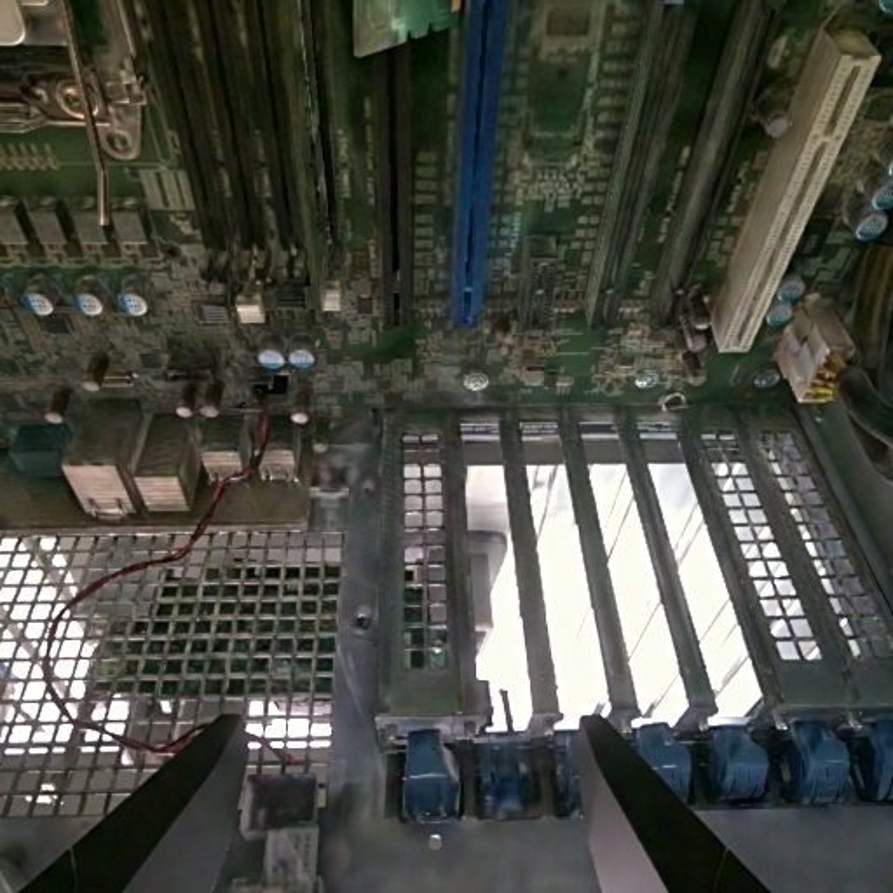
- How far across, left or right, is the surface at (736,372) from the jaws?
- Right 10.4 cm.
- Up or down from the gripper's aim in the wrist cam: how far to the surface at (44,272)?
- Up 5.0 cm.
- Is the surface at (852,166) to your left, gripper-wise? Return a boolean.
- False
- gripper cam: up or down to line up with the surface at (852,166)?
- Up.
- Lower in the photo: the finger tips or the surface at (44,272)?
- The finger tips.
